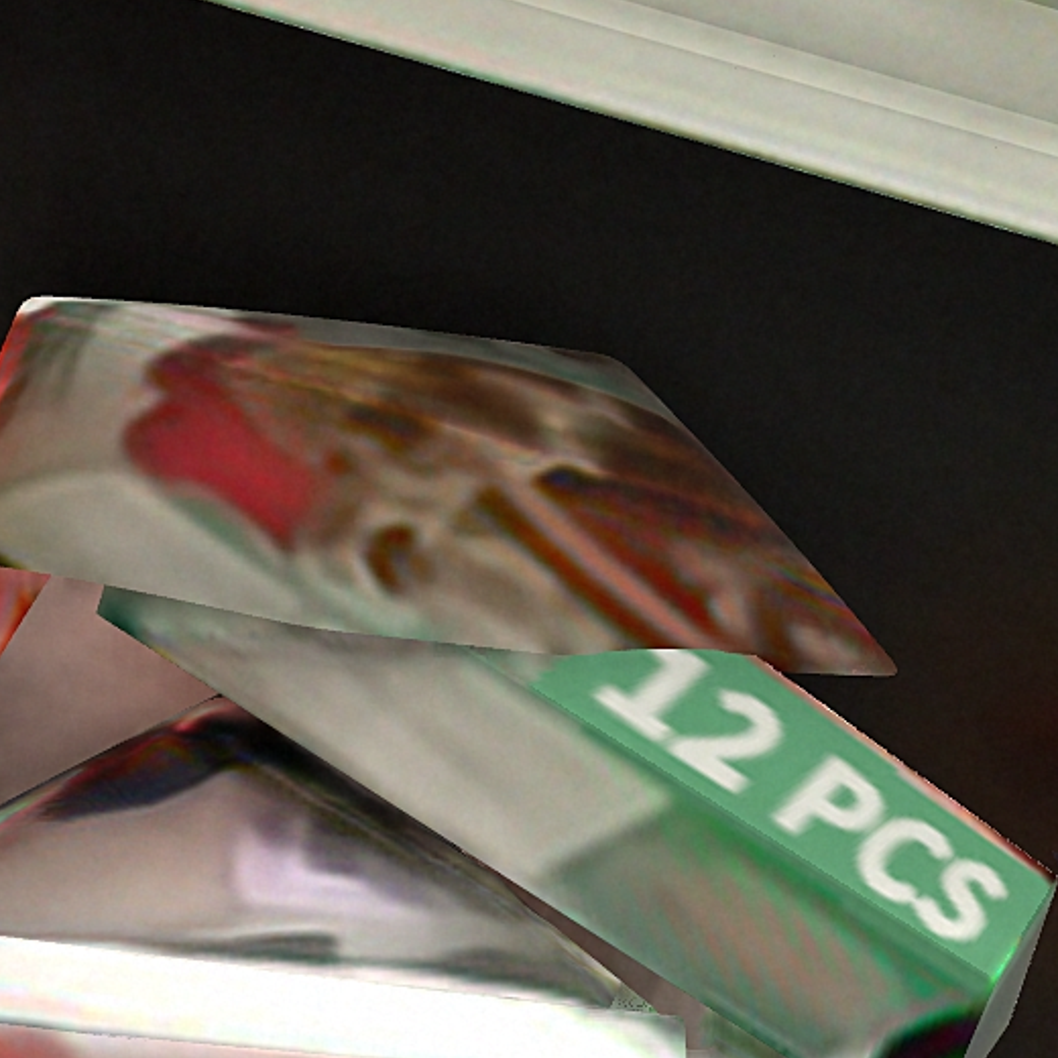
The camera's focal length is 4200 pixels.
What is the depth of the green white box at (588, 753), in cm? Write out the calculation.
True span ≈ 5.0 cm
Opposite edges: (508, 878), (656, 649)
Span in the image = √((656 - 508)² + (878 - 649)²) = 273 px
Distance from the camera = focal length · true span / span in the image = 4200 · 5.0 / 273 = 76.9 cm
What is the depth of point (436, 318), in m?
0.866
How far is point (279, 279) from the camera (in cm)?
86.7
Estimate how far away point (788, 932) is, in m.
0.749
